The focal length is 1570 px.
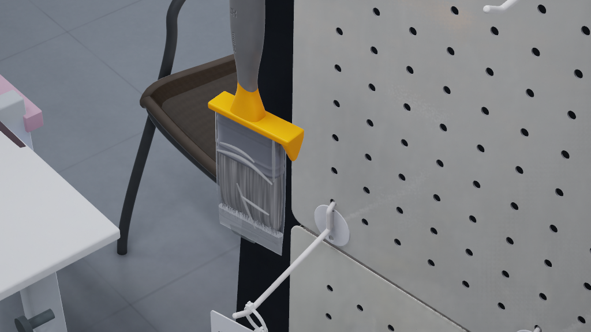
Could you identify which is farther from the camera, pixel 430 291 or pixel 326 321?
pixel 326 321

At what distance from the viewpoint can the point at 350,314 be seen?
44.71 inches

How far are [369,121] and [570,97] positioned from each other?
29.4 cm

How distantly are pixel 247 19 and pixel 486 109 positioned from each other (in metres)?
0.233

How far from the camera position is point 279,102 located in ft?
3.981

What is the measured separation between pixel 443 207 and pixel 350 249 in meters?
0.116

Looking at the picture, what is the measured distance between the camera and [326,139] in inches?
41.48

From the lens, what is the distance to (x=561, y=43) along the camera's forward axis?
33.87 inches

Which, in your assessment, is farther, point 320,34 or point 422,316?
point 422,316

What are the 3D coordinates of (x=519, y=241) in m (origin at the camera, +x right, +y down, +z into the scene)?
(0.138, 0.047, 0.966)

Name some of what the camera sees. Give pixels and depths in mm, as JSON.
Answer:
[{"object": "chair", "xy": [188, 129], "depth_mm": 2849}]

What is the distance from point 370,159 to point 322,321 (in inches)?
4.98

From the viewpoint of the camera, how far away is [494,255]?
98.9 cm

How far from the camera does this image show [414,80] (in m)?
0.961

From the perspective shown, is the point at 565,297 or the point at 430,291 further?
the point at 430,291

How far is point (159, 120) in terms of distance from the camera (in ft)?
9.452

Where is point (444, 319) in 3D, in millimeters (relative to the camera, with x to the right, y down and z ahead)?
(101, 104, 1060)

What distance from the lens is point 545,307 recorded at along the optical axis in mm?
979
